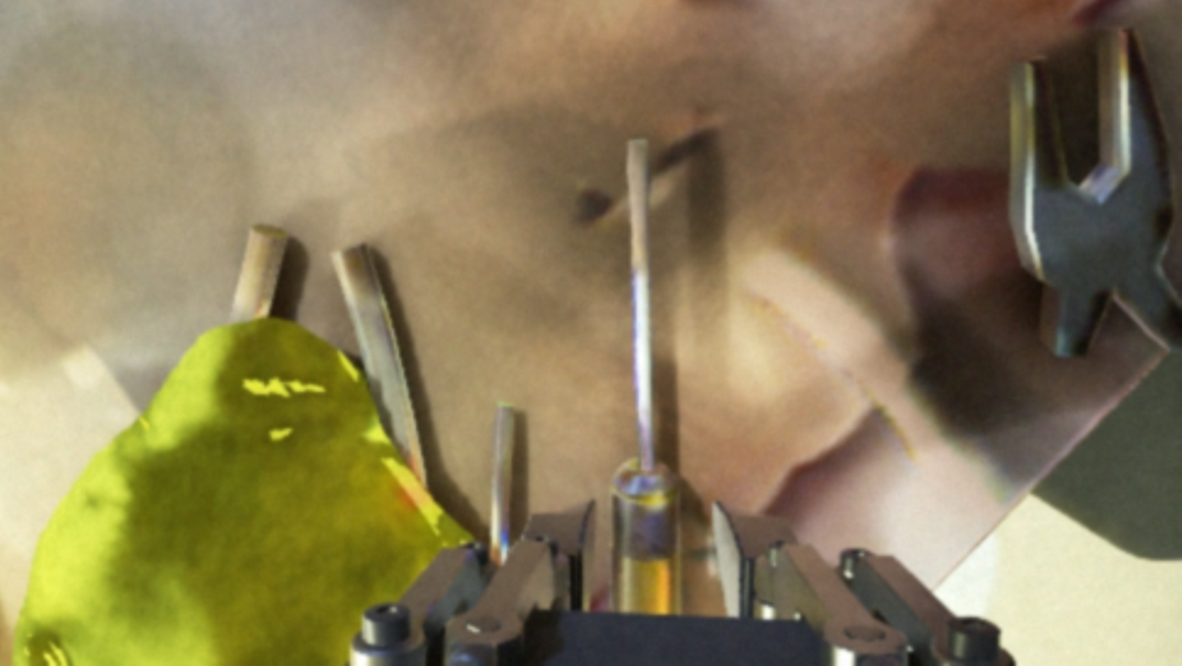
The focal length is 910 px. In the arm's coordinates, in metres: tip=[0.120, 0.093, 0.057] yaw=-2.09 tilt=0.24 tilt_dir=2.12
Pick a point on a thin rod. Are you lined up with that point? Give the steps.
Thin rod: at (505, 429)
Where the gripper would land: (657, 494)
Error right in the image: about -0.040 m
Error up in the image: about 0.017 m
Image right, in the arm's axes = (cos(yaw), sin(yaw)) = (cos(-2.09), sin(-2.09)) = (-0.496, -0.868)
Image up, in the arm's axes = (-sin(yaw), cos(yaw)) = (0.868, -0.496)
Move = error right * image right + error up * image up = -0.040 * (-0.496, -0.868) + 0.017 * (0.868, -0.496) = (0.035, 0.026) m
Target = tip + move = (0.120, 0.093) + (0.035, 0.026) = (0.155, 0.119) m
Distance to move = sqrt(0.035^2 + 0.026^2) = 0.044 m
Lined up (within 0.02 m)? 0.044 >= 0.02, so no
